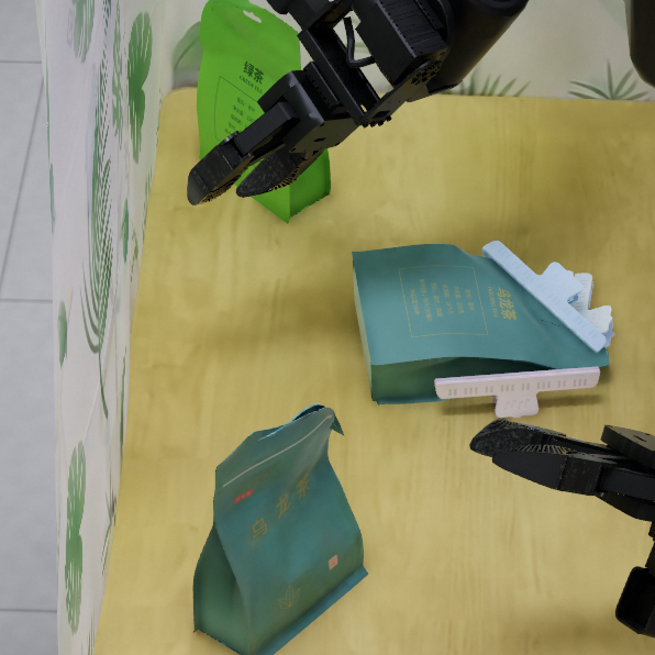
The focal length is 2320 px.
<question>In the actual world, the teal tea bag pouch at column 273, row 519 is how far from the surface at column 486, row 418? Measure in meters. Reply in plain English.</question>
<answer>My estimate is 0.34 meters.</answer>
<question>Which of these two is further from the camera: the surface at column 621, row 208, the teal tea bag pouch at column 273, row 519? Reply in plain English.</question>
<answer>The surface at column 621, row 208 is the more distant one.</answer>
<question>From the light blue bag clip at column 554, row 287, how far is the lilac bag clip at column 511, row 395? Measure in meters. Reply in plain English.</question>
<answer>roughly 0.14 meters</answer>
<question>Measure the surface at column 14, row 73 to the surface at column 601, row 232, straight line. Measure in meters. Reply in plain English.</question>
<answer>1.70 meters or so.</answer>
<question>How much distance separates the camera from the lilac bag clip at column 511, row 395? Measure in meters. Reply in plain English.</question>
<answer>About 2.16 meters from the camera.</answer>
